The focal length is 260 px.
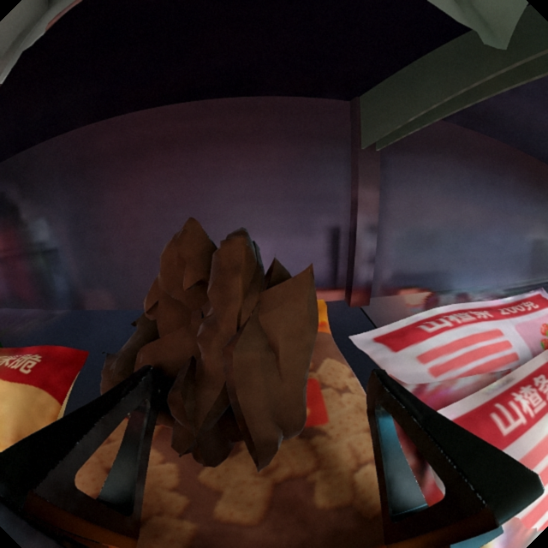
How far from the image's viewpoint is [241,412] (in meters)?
0.070

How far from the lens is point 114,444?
0.097 metres

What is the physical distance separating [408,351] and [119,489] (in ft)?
0.579

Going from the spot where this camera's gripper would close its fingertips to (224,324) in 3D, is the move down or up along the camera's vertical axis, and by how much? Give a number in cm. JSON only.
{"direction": "up", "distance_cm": 2.8}

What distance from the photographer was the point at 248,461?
0.323 ft

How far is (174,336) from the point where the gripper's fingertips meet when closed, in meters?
0.039

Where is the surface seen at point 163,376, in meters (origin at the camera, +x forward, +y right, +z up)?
(0.091, -0.045, -0.041)

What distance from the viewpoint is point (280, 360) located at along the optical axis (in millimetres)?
72

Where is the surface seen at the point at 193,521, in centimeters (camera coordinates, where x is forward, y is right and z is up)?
(6.4, -3.2, -9.7)

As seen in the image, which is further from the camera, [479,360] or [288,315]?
[479,360]

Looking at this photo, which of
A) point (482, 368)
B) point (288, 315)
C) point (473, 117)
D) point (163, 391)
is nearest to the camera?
point (288, 315)

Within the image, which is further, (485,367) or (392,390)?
(485,367)

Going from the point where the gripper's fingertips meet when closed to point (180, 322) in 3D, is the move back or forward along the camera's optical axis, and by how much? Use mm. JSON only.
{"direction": "forward", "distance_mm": 44}

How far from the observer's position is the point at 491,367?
0.413 ft

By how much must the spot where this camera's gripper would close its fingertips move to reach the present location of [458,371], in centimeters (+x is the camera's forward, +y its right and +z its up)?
(3.5, 12.6, -2.1)

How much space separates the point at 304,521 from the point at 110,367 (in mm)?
139

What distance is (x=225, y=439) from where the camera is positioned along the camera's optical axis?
0.089 m

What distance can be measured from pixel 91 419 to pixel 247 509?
7.1 centimetres

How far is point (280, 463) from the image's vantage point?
97mm

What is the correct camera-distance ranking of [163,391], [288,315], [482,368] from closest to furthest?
[288,315], [163,391], [482,368]

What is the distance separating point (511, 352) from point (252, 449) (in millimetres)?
198

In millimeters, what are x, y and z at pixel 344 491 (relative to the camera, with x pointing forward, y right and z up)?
(79, 30, -92)

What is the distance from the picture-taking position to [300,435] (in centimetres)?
11.3

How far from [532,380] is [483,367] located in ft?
0.130

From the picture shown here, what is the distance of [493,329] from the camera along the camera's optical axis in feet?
0.485

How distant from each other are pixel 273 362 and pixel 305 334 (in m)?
0.013

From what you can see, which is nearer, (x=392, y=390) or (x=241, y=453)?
(x=392, y=390)
